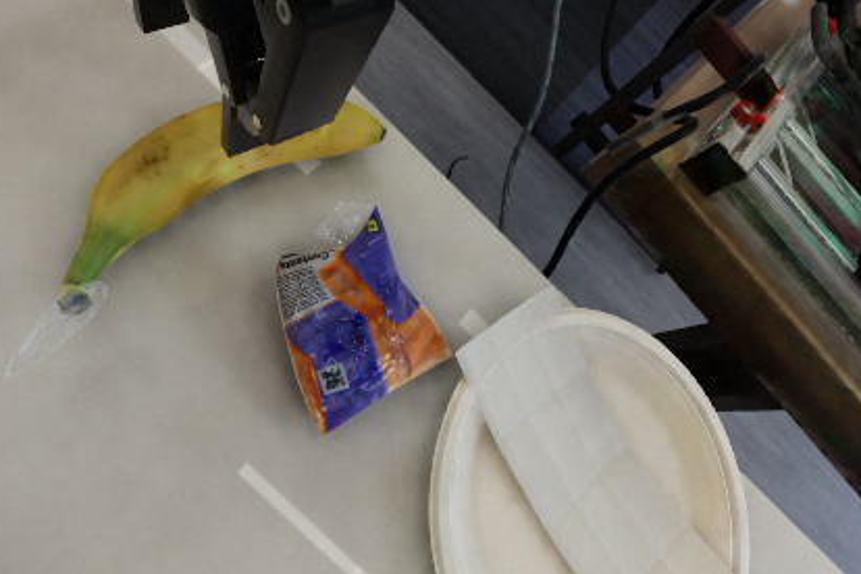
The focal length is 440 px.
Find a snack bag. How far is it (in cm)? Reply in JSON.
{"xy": [373, 354], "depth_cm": 21.5}
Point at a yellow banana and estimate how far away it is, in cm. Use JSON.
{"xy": [148, 173], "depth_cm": 20.6}
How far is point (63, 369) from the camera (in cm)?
20.4
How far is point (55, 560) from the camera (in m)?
0.185
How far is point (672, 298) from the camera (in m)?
1.578
